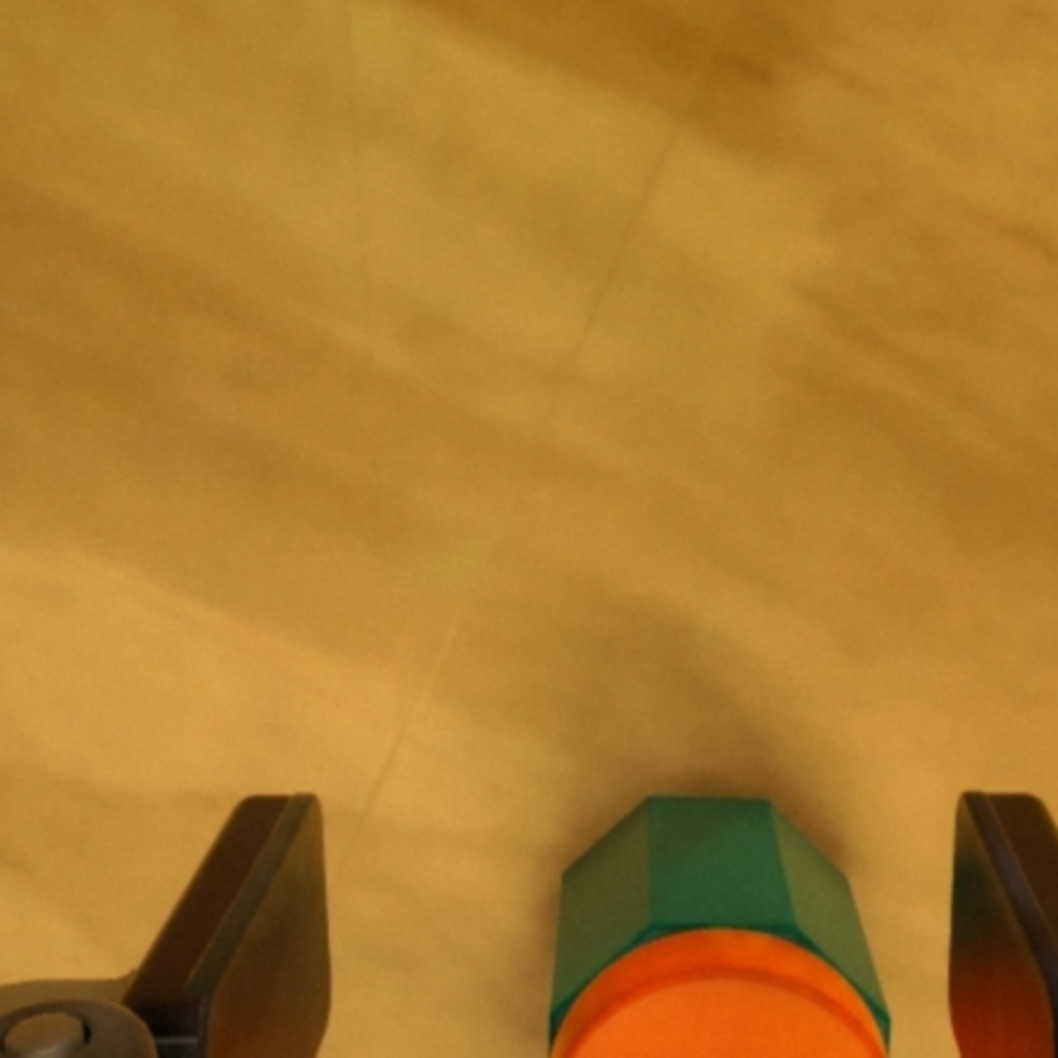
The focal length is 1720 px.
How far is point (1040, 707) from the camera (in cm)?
21.9
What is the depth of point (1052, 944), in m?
0.12
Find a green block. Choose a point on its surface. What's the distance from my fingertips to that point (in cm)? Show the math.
Where the fingertips would meet: pixel (639, 883), depth ≈ 15.2 cm
Green block: pixel (707, 868), depth ≈ 19.7 cm
Forward = object depth - fingertip depth = 19.7 - 15.2 = 4.5 cm
Right of the fingertips ≈ 0.7 cm
Down from the fingertips ≈ 0.8 cm
Straight-line distance = √(forward² + right² + down²) = √(4.5² + 0.7² + 0.8²) = 4.6 cm
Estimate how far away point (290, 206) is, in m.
0.20
